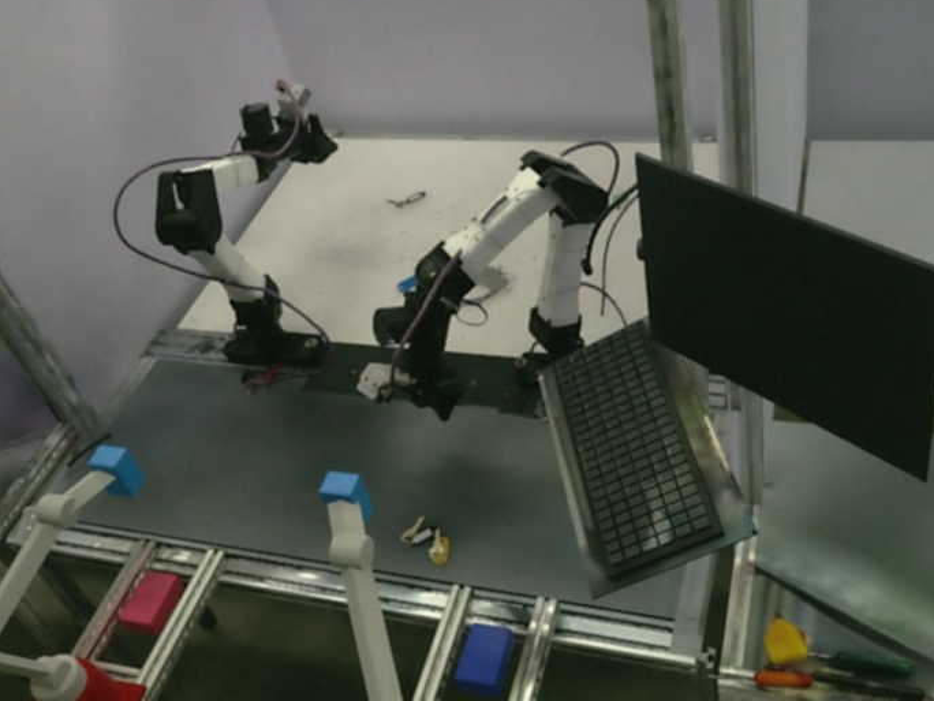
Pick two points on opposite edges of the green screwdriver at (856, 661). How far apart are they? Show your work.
True span ~ 13.2 cm
Edge pixels: (807, 654), (911, 669)
Apparent span = sqrt((911 - 807)**2 + (669 - 654)**2) = 105 px
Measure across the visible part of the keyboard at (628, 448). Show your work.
True span ~ 14.3 cm
Edge pixels: (577, 468), (684, 427)
Apparent span = sqrt((684 - 577)**2 + (468 - 427)**2) = 115 px
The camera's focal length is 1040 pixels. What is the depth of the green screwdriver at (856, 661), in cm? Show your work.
Distance from the camera = focal length * true span / apparent span = 1040 * 13.2 / 105 = 130.7 cm
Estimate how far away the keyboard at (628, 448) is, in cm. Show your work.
Distance from the camera = focal length * true span / apparent span = 1040 * 14.3 / 115 = 129.3 cm
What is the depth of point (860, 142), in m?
2.229
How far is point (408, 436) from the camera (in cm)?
181.7
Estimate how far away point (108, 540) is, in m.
1.764
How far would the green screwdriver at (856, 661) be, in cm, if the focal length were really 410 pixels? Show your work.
Distance from the camera = focal length * true span / apparent span = 410 * 13.2 / 105 = 51.5 cm
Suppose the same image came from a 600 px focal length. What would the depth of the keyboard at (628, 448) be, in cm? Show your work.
Distance from the camera = focal length * true span / apparent span = 600 * 14.3 / 115 = 74.6 cm
